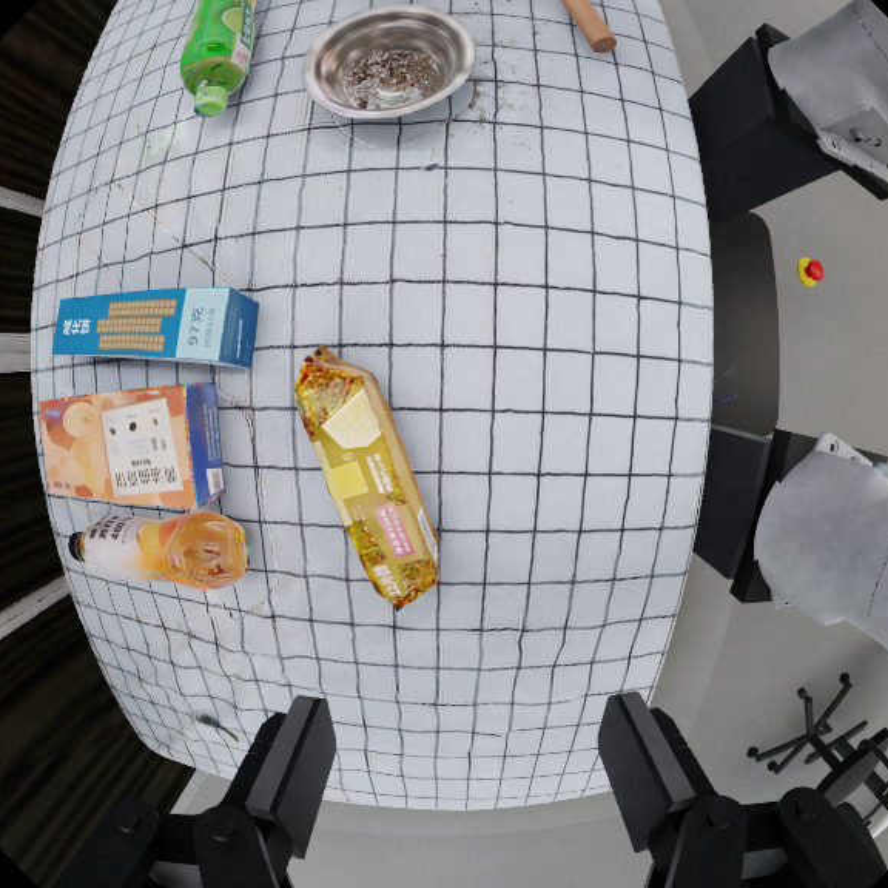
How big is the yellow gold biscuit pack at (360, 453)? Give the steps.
True size ≈ 19.0 cm
Opposite edges: (320, 346), (415, 599)
Size in pixels = √((415 - 320)² + (599 - 346)²) = 270 px
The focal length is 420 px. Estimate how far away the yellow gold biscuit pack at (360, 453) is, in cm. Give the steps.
Depth = focal length · true size / size in pixels = 420 · 19.0 / 270 = 29.6 cm
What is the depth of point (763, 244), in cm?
74.9
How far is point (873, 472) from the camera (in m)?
0.223
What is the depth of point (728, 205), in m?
0.495
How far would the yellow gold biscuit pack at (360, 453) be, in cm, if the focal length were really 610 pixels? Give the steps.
Depth = focal length · true size / size in pixels = 610 · 19.0 / 270 = 42.9 cm
